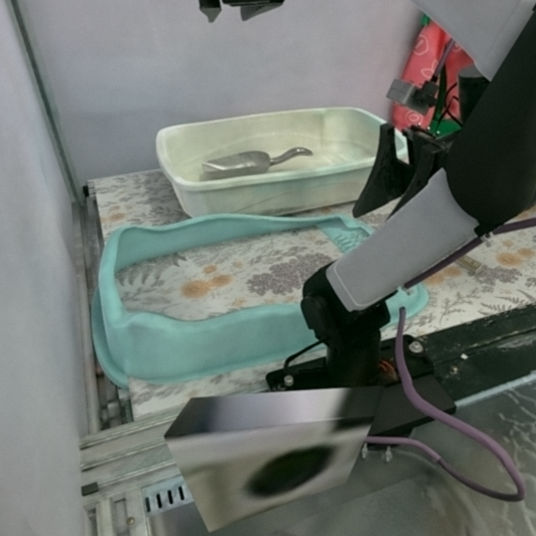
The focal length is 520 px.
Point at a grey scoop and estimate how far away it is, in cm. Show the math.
Location: (218, 167)
Endpoints: (203, 169), (313, 155)
Apparent size = √((313 − 203)² + (169 − 155)²) = 111 px
Real size ≈ 23.5 cm
Distance = focal length × real size ÷ apparent size = 520 × 23.5 ÷ 111 = 110.1 cm
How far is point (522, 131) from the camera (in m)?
0.30
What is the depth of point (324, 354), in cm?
68.2
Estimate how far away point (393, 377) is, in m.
0.62
